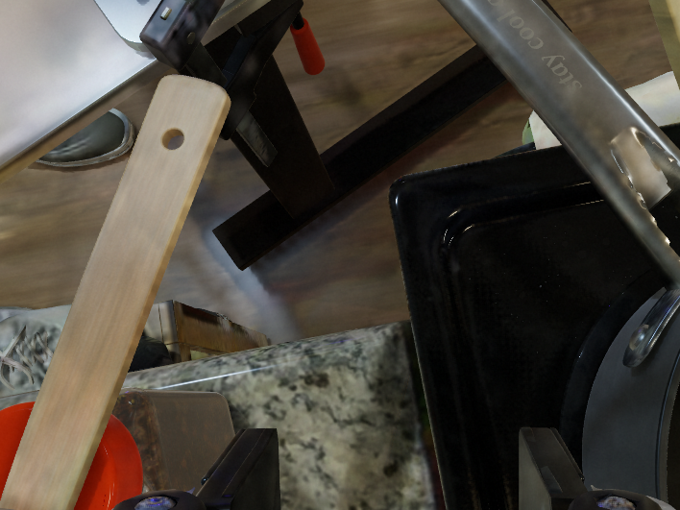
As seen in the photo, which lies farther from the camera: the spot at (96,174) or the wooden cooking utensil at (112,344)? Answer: spot at (96,174)
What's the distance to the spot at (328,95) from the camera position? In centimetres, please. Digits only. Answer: 133
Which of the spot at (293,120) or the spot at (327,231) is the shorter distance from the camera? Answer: spot at (293,120)
